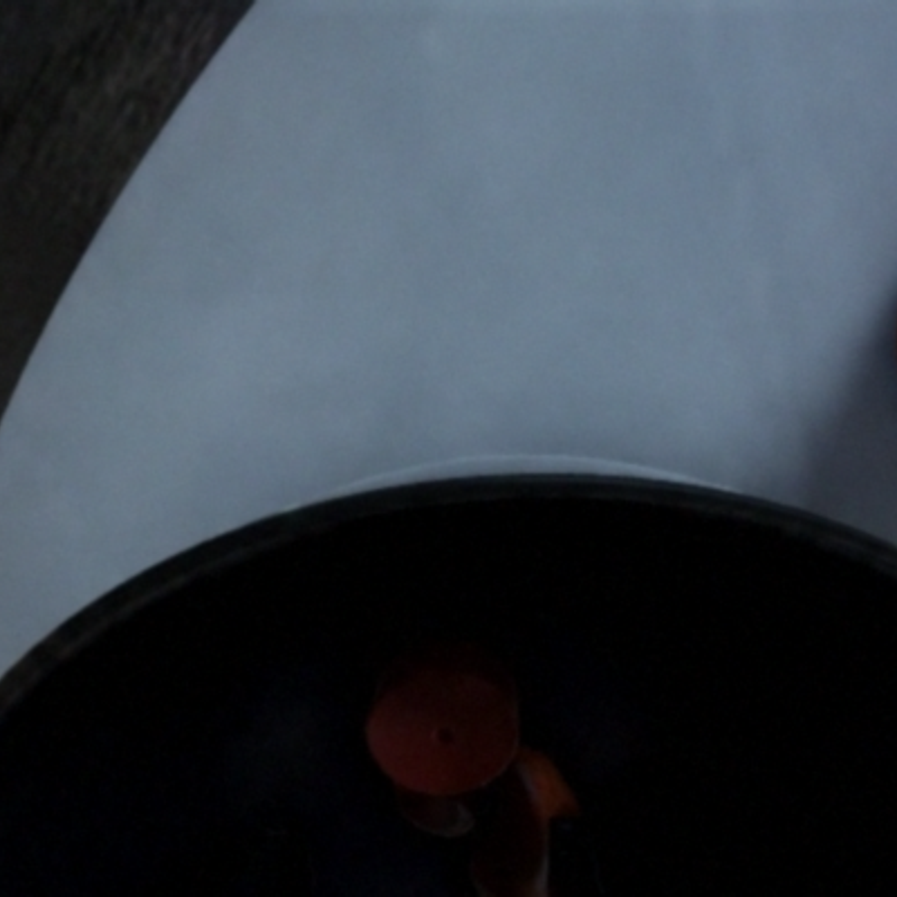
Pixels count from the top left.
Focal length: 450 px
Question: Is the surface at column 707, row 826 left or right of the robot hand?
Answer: right

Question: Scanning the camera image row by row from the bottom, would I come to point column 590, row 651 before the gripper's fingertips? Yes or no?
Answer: no

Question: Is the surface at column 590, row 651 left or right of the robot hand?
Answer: right

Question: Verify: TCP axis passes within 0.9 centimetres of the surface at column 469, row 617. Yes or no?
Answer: no

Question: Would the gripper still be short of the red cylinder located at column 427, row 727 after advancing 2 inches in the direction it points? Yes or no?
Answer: no

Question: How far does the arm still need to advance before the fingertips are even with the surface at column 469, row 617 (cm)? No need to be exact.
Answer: 4 centimetres

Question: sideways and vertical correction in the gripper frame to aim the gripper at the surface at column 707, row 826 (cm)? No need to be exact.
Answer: 7 centimetres right, 4 centimetres down

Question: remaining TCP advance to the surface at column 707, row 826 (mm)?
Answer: 26 millimetres

